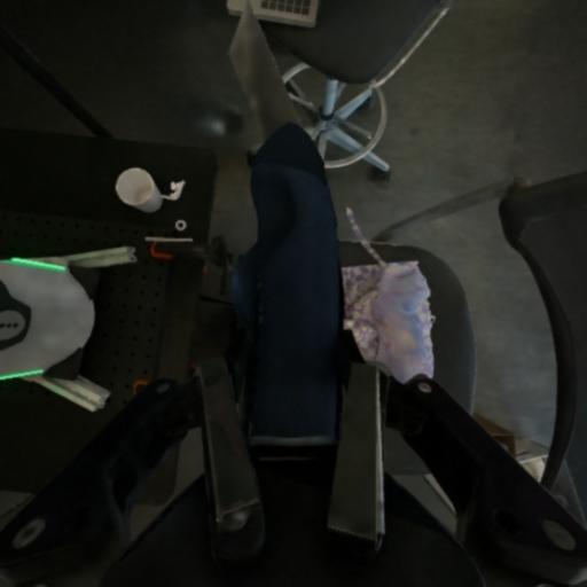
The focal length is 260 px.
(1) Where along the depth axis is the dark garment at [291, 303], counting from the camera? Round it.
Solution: approx. 13cm
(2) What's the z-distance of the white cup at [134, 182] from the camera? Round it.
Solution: approx. 43cm
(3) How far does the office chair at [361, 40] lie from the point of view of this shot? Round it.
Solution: approx. 58cm
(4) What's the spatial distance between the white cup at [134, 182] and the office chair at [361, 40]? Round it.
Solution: approx. 59cm
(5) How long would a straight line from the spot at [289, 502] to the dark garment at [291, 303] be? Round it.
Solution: approx. 8cm
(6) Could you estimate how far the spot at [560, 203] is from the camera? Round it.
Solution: approx. 30cm
